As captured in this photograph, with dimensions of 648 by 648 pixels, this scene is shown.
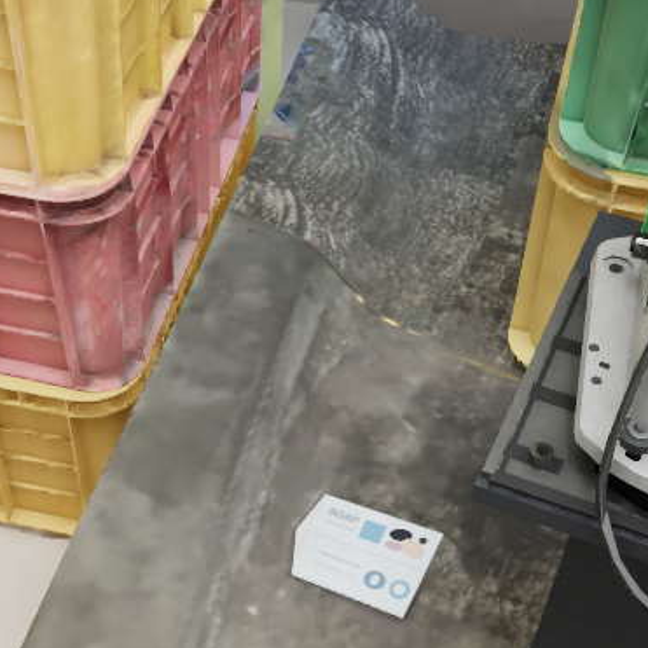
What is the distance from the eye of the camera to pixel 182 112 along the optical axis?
1276 mm

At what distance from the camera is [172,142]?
1.26 metres

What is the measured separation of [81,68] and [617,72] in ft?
1.41

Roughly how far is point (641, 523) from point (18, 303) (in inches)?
29.49

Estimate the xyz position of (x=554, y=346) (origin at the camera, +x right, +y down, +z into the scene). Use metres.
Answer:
(0.123, 0.013, 0.664)

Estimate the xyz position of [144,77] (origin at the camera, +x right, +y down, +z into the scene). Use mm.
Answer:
(-167, -225, 1140)

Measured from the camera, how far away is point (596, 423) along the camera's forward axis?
23.21 inches

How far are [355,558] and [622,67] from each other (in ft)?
1.50

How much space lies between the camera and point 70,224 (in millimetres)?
1058

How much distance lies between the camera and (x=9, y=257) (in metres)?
1.13

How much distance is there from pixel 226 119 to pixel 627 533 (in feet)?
3.39

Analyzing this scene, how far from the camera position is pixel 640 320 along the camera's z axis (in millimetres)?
627

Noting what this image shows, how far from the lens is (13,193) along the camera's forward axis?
1.04 m

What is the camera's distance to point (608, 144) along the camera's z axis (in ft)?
3.48
